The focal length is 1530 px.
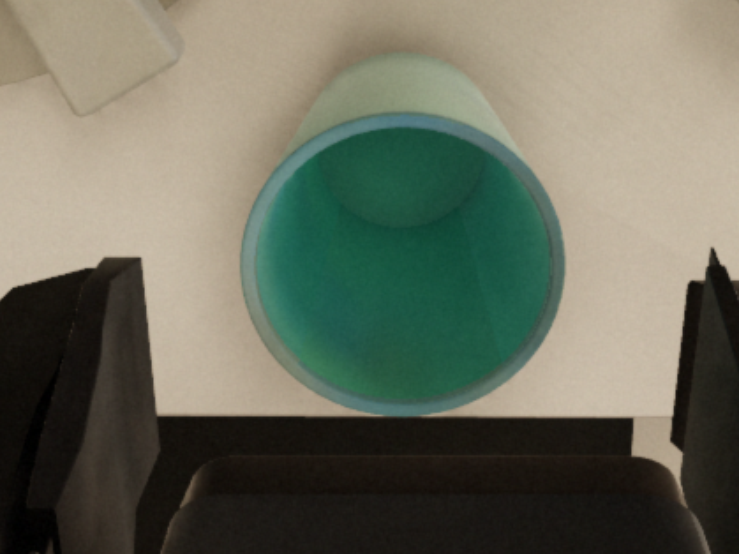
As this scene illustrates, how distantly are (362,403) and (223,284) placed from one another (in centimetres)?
6.0

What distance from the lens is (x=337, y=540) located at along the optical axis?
75 millimetres

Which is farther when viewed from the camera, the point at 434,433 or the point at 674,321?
the point at 434,433

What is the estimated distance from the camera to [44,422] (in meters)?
0.121

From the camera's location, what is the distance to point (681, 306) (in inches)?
9.79

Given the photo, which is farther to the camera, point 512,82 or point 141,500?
point 141,500

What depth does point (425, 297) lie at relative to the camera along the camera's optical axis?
22.0cm

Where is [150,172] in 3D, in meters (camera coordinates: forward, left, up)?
(0.242, 0.034, 0.017)

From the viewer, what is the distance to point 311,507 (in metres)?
0.077

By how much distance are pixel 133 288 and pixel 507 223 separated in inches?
3.34

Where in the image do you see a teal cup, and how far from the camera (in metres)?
(343, 265), 0.224 metres

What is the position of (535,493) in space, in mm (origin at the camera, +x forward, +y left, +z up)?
(79, -8, -11)

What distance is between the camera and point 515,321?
19.8 centimetres

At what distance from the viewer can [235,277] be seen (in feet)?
0.814

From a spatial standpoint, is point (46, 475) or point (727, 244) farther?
point (727, 244)

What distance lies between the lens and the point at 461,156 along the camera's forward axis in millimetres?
238

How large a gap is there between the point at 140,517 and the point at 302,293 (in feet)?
2.134
